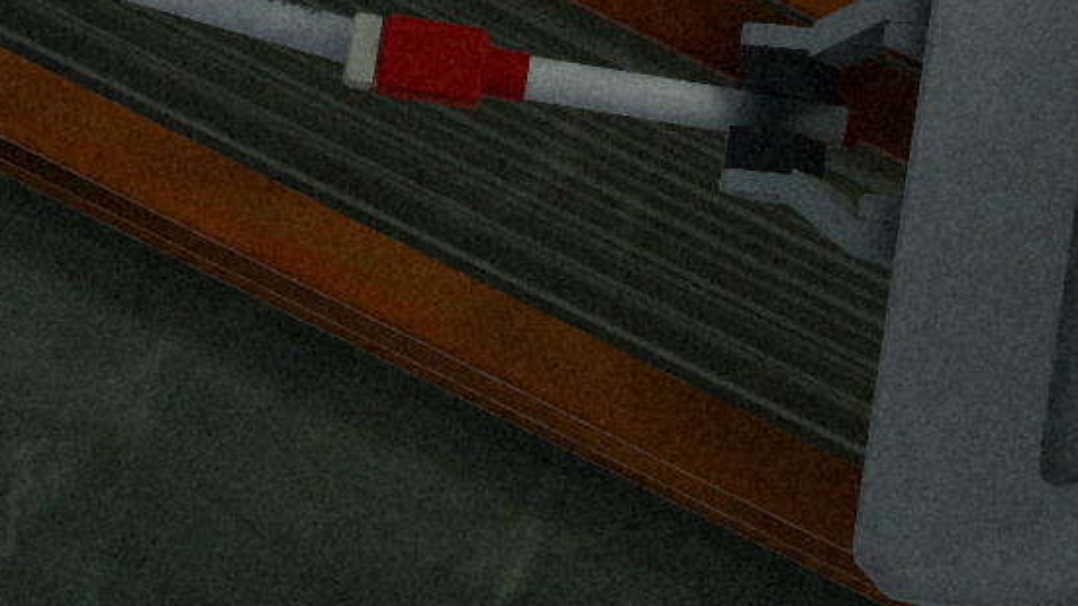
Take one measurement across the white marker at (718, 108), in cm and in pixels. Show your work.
Real size: about 7.4 cm
Endpoints: (527, 77), (858, 131)
Apparent size = sqrt((858 - 527)^2 + (131 - 77)^2) = 335 px
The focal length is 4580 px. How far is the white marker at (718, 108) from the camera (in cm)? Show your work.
Depth = focal length * real size / apparent size = 4580 * 7.4 / 335 = 101.2 cm
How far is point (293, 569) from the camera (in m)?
1.32
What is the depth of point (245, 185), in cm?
103.8
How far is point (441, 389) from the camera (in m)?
1.33
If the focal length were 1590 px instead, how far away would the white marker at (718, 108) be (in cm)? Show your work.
Depth = focal length * real size / apparent size = 1590 * 7.4 / 335 = 35.1 cm
